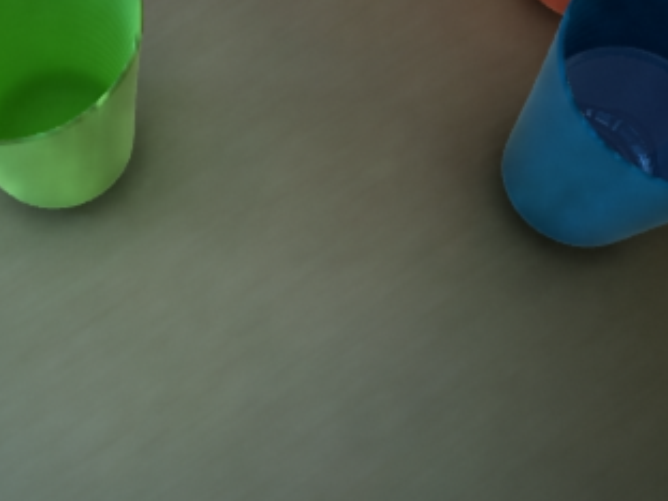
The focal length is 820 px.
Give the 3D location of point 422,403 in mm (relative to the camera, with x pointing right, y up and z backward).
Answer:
(30, -54, -291)

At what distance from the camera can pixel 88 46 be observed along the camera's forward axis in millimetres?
284

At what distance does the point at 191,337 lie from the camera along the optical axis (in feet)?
0.94

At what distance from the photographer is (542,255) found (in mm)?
314

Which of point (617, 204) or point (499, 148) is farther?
point (499, 148)

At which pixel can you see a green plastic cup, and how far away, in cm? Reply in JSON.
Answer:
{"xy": [39, 39], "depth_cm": 28.3}

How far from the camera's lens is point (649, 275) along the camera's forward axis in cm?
31.7

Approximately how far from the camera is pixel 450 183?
317 millimetres

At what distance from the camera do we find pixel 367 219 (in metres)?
0.31

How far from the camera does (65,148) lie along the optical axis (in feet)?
0.74

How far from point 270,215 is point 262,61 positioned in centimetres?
6.4

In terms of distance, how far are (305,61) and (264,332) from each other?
10.9cm

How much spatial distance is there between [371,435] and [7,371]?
0.425 feet

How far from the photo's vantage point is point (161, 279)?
0.29 m

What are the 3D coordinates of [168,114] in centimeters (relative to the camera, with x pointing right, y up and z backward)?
(-6.4, 5.2, -31.0)

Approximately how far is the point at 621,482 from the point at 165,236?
0.18 metres

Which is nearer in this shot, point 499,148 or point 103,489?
point 103,489
